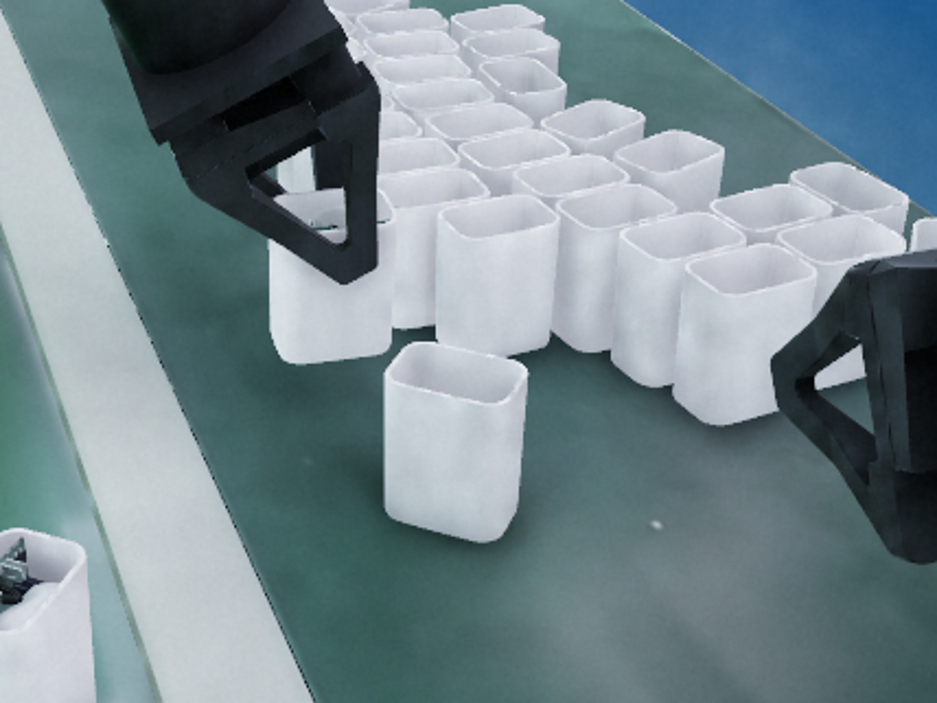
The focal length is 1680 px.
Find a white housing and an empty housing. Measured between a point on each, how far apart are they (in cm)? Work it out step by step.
White housing: pixel (360, 320), depth ≈ 59.1 cm
Empty housing: pixel (721, 362), depth ≈ 58.9 cm
Gap in the image plane ≈ 12.8 cm
Depth gap = 59.1 − 58.9 = 0.2 cm
Total distance = √(gap in the image plane² + depth gap²) = √(12.8² + 0.2²) = 12.8 cm
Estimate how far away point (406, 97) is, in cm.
75.3
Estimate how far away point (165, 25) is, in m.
0.513
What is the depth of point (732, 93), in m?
0.877
